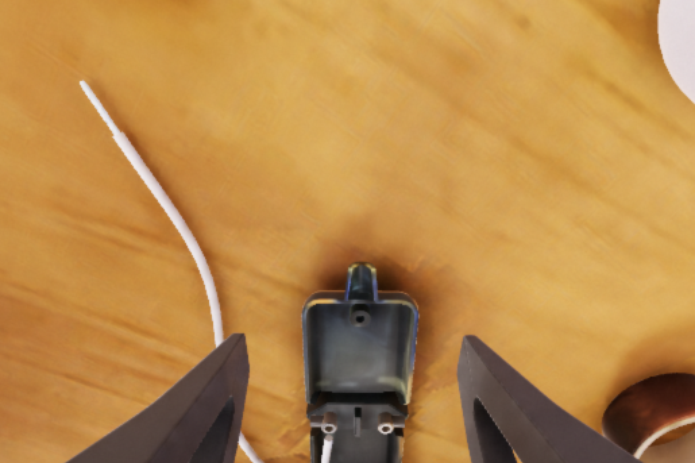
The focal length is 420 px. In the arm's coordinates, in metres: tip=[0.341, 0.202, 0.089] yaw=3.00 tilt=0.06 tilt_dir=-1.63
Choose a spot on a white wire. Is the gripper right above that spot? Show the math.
White wire: at (181, 223)
Spot straight below the gripper: (354, 301)
Error right in the picture ≈ -0.049 m
Error up in the picture ≈ 0.025 m
Picture right, in the arm's axes = (cos(yaw), sin(yaw)) = (cos(3.00), sin(3.00)) = (-0.990, 0.141)
Picture up, in the arm's axes = (-sin(yaw), cos(yaw)) = (-0.141, -0.990)
Move = error right × picture right + error up × picture up = -0.049 × (-0.990, 0.141) + 0.025 × (-0.141, -0.990) = (0.045, -0.032) m
Target = tip + move = (0.341, 0.202) + (0.045, -0.032) = (0.386, 0.170) m
Length of the move = √(0.045² + (-0.032)²) = 0.055 m
Lined up (within 0.02 m)? 0.055 ≥ 0.02, so no
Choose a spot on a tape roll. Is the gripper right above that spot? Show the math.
Tape roll: at (624, 416)
Spot straight below the gripper: (354, 301)
Error right in the picture ≈ 0.095 m
Error up in the picture ≈ -0.045 m
Picture right, in the arm's axes = (cos(yaw), sin(yaw)) = (cos(3.00), sin(3.00)) = (-0.990, 0.141)
Picture up, in the arm's axes = (-sin(yaw), cos(yaw)) = (-0.141, -0.990)
Move = error right × picture right + error up × picture up = 0.095 × (-0.990, 0.141) + (-0.045) × (-0.141, -0.990) = (-0.088, 0.058) m
Target = tip + move = (0.341, 0.202) + (-0.088, 0.058) = (0.253, 0.260) m
Length of the move = √((-0.088)² + 0.058²) = 0.105 m
Lined up (within 0.02 m)? 0.105 ≥ 0.02, so no
